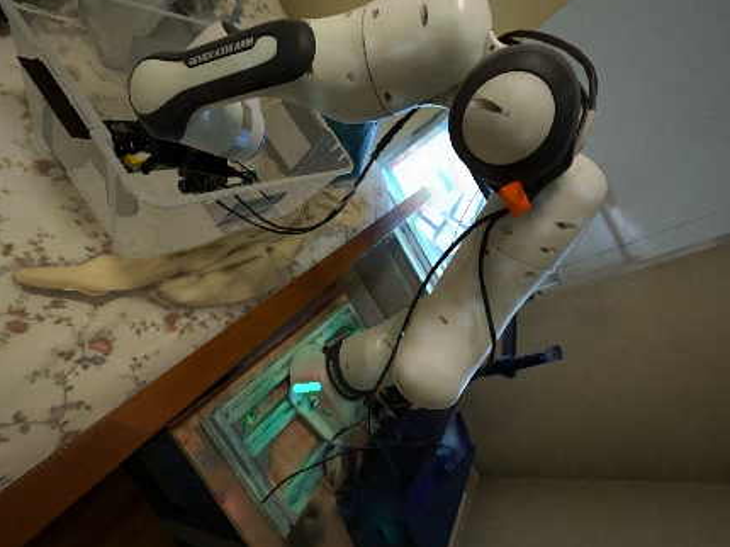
1. How much distance separates the camera from the cream cloth at (x=230, y=276)? Answer in cm. Just the number.
70.7
2. How much distance separates the camera from the point at (x=238, y=496)? Answer in cm. Just the number.
55.3
3. How far is the point at (x=250, y=92) from where the picture was taken? Answer in cm. Just the number.
36.3
4. How far from the camera would you say the point at (x=196, y=524) is? Answer in cm. Just the number.
82.8
5. Next: the point at (x=5, y=335) or the point at (x=187, y=293), which is closer to the camera?
point at (x=5, y=335)
6. Can you estimate how far the point at (x=5, y=335) is from the point at (x=238, y=496)? Answer in cm. Just the number.
44.1
7. Depth of the point at (x=404, y=343) from the viewer? Answer in cm. Just the number.
46.6
8. Please tell me the depth of the point at (x=683, y=320) as seen from the camera. Answer in cm. Just the number.
134.5
